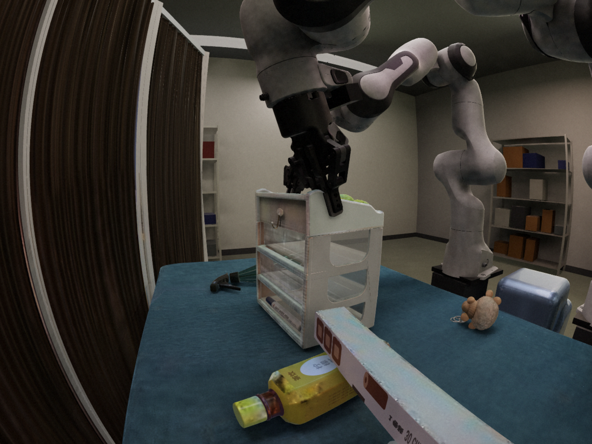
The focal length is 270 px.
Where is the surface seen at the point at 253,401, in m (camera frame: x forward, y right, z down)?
(0.234, -0.044, 0.185)

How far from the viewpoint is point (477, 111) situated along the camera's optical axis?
0.632 meters

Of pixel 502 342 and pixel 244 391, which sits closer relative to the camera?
pixel 244 391

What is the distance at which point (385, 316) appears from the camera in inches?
20.39

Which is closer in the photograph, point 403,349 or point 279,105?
point 279,105

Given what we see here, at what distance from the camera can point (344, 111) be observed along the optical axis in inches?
22.30

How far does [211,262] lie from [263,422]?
731 mm

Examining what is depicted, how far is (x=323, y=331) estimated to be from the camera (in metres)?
0.311

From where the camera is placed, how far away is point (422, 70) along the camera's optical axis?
1.907ft

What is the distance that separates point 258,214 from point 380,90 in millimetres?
361

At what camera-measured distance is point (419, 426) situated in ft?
0.454

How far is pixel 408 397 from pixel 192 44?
5.054 feet

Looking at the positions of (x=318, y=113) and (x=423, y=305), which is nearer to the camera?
(x=318, y=113)

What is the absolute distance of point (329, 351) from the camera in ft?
0.961

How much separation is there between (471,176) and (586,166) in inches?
13.98

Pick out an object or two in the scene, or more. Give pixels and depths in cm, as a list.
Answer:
- beige plush keychain (482, 307): 40.0 cm
- white drawer organizer (311, 264): 38.5 cm
- long white box (414, 420): 14.4 cm

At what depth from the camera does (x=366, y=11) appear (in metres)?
0.231

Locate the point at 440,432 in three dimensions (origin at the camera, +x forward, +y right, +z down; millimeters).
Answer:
(126, 99, 145)
